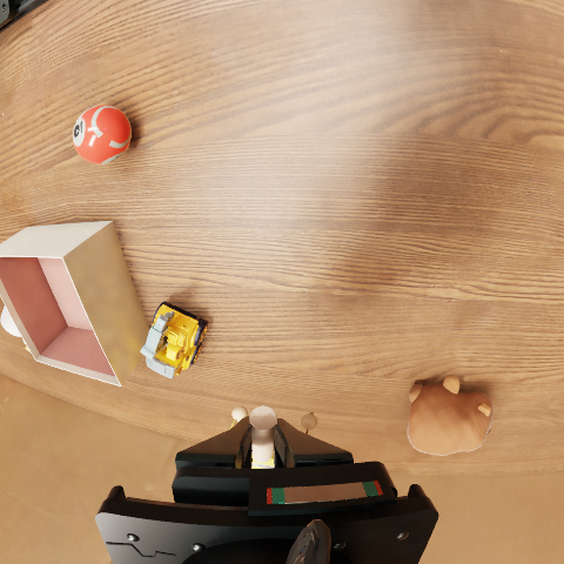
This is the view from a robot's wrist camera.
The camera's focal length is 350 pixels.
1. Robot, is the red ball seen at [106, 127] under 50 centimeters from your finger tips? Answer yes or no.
yes
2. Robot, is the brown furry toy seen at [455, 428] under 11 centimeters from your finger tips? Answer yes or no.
no
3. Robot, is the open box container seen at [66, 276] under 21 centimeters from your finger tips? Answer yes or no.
no
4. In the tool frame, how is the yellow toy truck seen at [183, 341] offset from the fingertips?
8.8 centimeters to the left / 2.1 centimeters down / 20.2 centimeters forward
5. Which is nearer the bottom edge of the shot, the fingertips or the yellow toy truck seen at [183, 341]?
the fingertips
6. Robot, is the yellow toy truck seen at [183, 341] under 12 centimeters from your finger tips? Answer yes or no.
no
